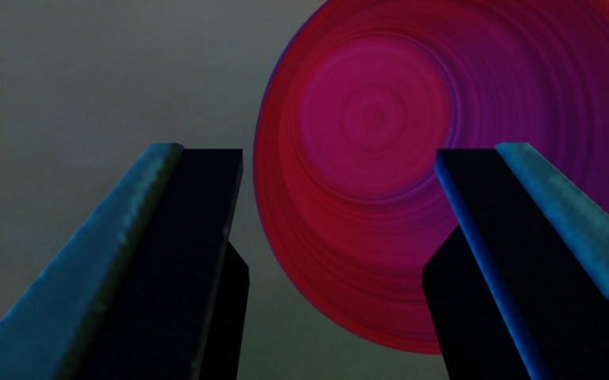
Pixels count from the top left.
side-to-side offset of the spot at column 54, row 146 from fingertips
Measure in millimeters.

90 millimeters left

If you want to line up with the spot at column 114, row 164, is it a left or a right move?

left

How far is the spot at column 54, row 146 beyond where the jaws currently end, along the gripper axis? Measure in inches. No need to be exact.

5 inches

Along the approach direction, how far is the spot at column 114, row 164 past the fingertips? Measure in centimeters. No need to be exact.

12 centimeters

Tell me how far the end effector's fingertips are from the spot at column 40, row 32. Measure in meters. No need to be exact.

0.16 meters

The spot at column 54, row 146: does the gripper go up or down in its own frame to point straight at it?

down

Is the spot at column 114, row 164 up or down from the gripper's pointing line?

down

